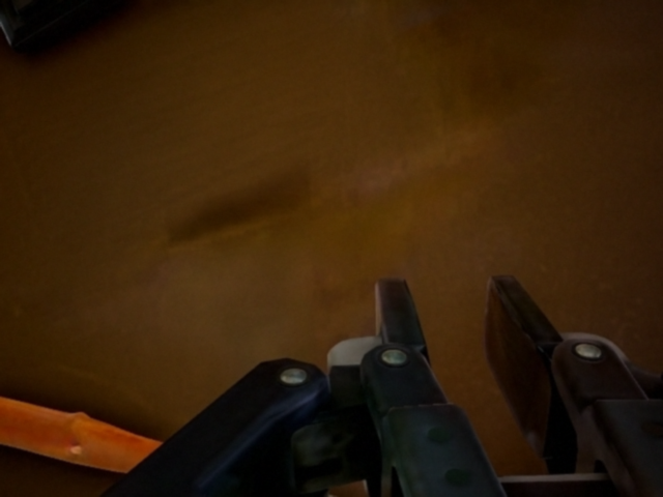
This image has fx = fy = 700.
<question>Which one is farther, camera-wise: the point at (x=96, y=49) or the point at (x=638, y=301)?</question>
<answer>The point at (x=96, y=49)</answer>
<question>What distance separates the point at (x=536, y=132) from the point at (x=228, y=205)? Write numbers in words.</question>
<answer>Thirteen centimetres</answer>
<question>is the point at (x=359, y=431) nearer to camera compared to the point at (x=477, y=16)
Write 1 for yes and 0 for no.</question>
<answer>1</answer>
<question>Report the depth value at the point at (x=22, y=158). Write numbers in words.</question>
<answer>Thirty-two centimetres</answer>
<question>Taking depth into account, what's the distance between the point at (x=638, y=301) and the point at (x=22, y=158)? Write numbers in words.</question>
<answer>Twenty-seven centimetres</answer>
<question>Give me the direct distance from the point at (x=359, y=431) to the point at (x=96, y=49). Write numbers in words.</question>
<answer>Twenty-seven centimetres</answer>
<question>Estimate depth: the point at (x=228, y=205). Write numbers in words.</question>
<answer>Thirty centimetres</answer>
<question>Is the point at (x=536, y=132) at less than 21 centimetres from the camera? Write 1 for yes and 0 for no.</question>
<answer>0</answer>
